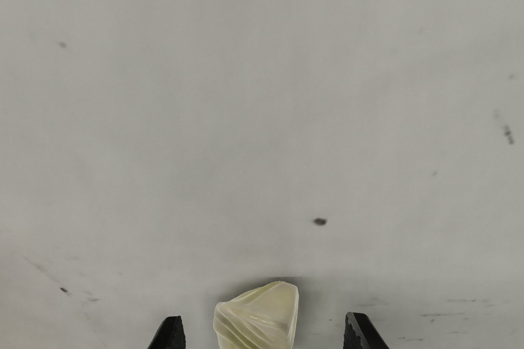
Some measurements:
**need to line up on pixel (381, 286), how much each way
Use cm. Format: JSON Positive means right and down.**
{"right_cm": 4.5, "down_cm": -0.5}

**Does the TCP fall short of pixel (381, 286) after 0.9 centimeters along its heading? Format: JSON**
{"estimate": true}

